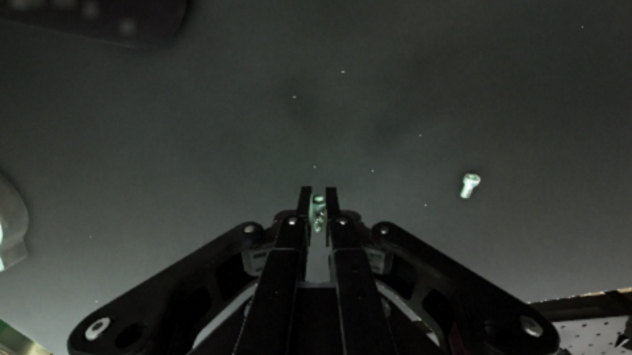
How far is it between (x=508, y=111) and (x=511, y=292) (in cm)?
25.7

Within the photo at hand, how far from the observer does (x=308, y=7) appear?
0.14 m

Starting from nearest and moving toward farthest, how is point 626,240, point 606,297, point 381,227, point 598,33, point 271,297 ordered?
point 271,297 < point 381,227 < point 598,33 < point 626,240 < point 606,297

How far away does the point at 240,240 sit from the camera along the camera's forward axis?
0.268 ft

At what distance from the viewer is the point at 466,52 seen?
0.15 m

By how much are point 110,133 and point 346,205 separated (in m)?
0.23

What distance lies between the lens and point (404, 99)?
16.6 cm

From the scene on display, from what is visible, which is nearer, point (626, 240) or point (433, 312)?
point (433, 312)

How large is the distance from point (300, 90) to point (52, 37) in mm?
192

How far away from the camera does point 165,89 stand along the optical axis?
16.9 cm

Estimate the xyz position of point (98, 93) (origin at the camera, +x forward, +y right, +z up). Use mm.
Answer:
(172, -184, 72)

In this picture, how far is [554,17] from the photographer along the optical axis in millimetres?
139

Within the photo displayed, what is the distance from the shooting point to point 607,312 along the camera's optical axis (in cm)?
28.1

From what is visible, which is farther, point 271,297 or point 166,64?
point 166,64

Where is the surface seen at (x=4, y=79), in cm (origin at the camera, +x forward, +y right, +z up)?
(17.0, -25.6, 8.1)

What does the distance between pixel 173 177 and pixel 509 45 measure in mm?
318

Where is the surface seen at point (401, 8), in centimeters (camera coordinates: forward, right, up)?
(14.0, 6.4, 12.4)

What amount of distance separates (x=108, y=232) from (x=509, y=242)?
0.47 metres

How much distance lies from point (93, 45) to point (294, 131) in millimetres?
167

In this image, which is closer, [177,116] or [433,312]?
[433,312]

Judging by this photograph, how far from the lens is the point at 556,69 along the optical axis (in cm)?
15.2

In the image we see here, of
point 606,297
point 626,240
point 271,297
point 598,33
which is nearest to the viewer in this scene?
point 271,297

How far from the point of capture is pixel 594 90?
0.16 meters
